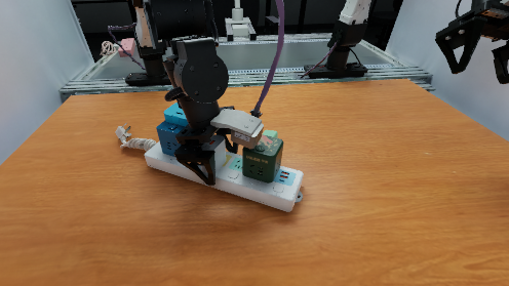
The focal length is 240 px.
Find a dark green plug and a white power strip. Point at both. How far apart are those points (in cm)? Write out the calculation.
Dark green plug: pixel (252, 167), depth ≈ 40.1 cm
White power strip: pixel (280, 196), depth ≈ 38.8 cm
Offset in the image plane ≈ 6.3 cm
Depth offset = 40.1 - 38.8 = 1.3 cm
Straight-line distance = √(offset in the image plane² + depth offset²) = √(6.3² + 1.3²) = 6.4 cm
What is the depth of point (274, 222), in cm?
38.5
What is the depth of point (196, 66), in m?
0.272
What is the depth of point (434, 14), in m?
0.800
